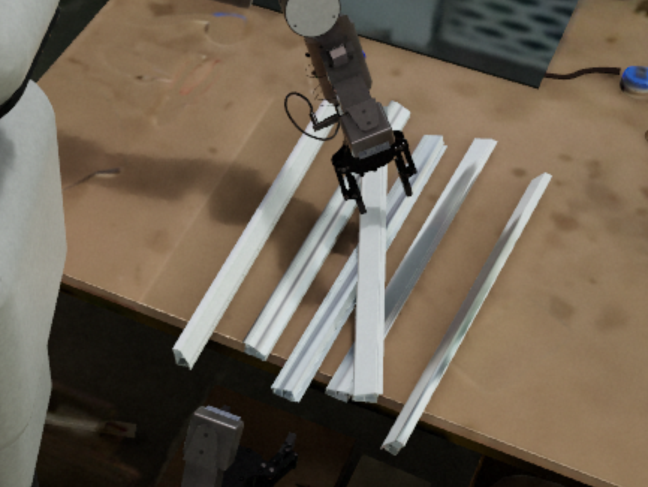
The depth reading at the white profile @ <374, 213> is 1.46 metres.
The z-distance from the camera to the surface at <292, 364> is 1.31 metres.
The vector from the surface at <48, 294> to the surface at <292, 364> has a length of 0.45 metres.
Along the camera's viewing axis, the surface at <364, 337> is 1.32 metres out.
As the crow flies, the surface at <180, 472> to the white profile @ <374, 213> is 0.74 metres.
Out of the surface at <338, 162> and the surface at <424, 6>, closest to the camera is the surface at <338, 162>.
